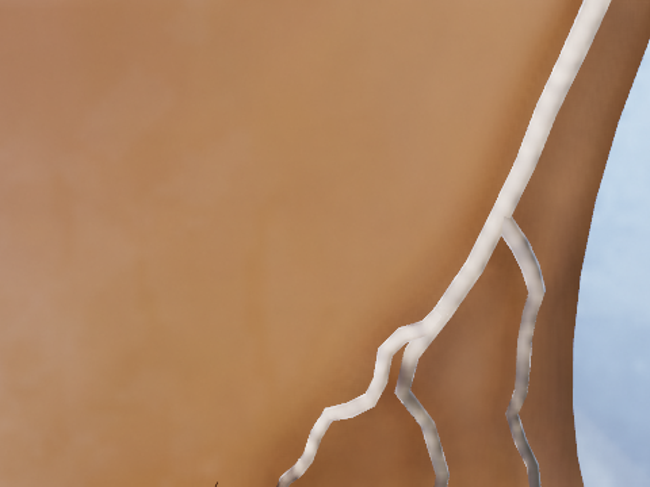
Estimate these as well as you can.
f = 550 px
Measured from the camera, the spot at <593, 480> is 9.9 centimeters away.
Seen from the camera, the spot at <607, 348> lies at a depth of 8.6 centimeters.
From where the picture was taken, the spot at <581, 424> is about 9.8 centimeters away.
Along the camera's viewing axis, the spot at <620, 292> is 8.2 centimeters out.
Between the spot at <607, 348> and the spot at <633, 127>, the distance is 3.4 centimeters.
